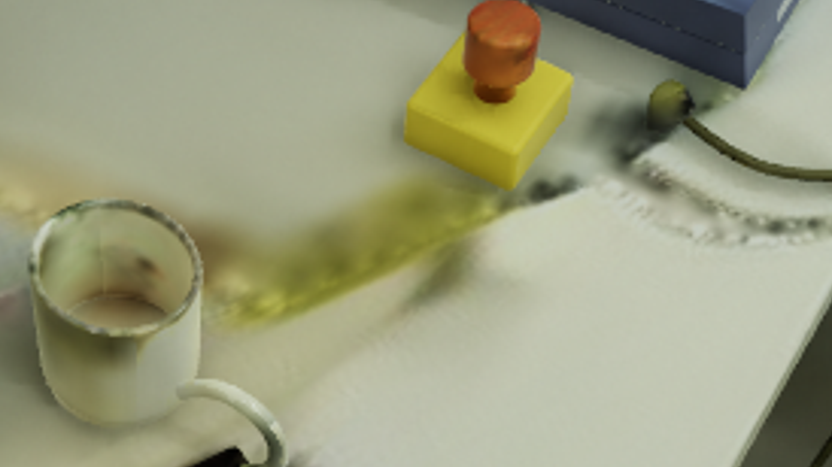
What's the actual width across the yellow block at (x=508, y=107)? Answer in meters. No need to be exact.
The width of the yellow block at (x=508, y=107) is 0.07 meters.
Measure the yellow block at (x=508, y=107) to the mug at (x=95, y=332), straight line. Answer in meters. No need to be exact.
The actual distance between the yellow block at (x=508, y=107) and the mug at (x=95, y=332) is close to 0.28 meters.
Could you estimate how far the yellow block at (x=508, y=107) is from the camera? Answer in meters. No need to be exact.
The yellow block at (x=508, y=107) lies at roughly 1.14 meters from the camera.
